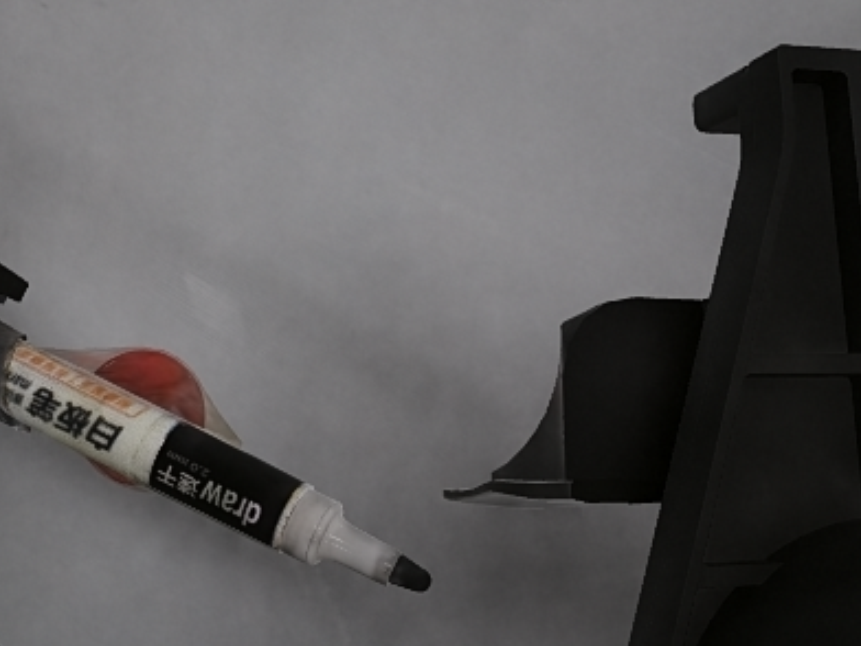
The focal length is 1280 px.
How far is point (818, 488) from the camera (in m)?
0.140
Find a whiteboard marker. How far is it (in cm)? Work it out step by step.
Position in the image: (27, 385)
Edges: (112, 483), (175, 356)
Size in pixels = sqrt((175 - 112)^2 + (483 - 356)^2) = 142 px
Physical size: about 3.0 cm
Depth = focal length * physical size / size in pixels = 1280 * 3.0 / 142 = 27.0 cm
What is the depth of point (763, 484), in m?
0.138
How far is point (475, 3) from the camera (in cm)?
30.6
